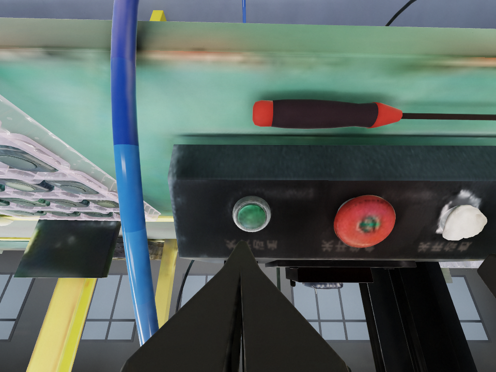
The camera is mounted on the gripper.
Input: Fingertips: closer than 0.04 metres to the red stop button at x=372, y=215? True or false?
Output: false
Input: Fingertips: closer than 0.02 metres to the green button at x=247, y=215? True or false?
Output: false
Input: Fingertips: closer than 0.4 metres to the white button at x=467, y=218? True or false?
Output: true
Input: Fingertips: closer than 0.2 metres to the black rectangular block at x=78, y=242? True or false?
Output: false
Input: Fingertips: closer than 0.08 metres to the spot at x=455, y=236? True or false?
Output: false
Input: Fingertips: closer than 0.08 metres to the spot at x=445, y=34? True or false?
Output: false
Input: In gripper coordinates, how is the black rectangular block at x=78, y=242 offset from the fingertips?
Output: 0.302 metres left, 0.155 metres down, 0.192 metres forward
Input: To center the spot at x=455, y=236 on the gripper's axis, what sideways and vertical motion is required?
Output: 0.153 metres right, 0.011 metres down
